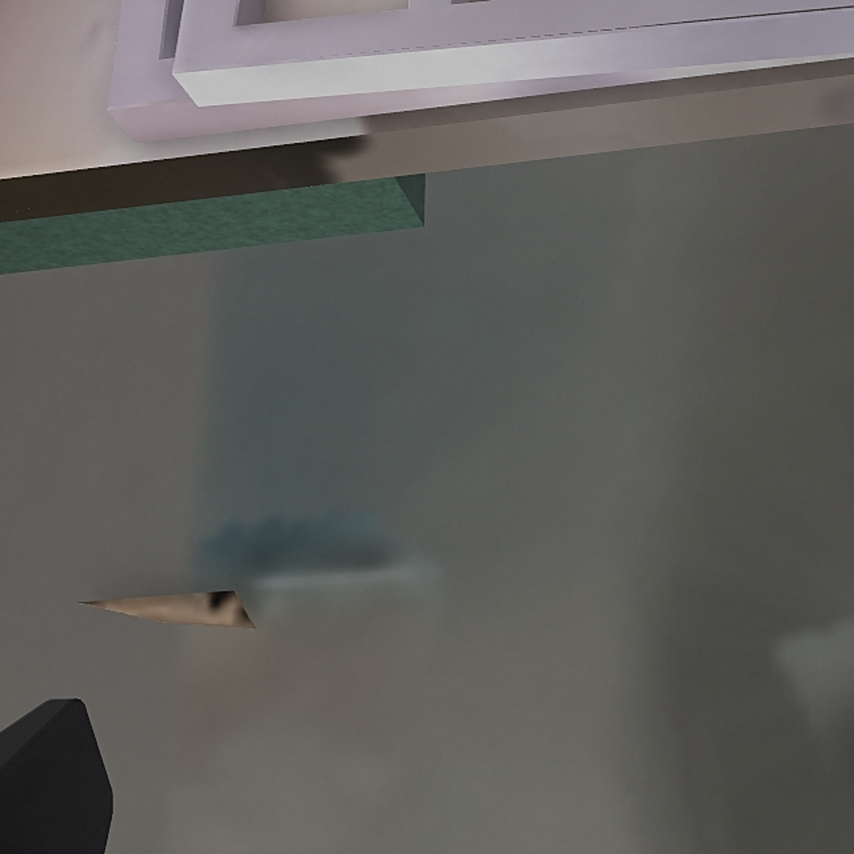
[request] Which is in closer range of the fingertips, the spot at pixel (x=583, y=20) or the spot at pixel (x=330, y=112)?
[reply] spot at pixel (x=583, y=20)
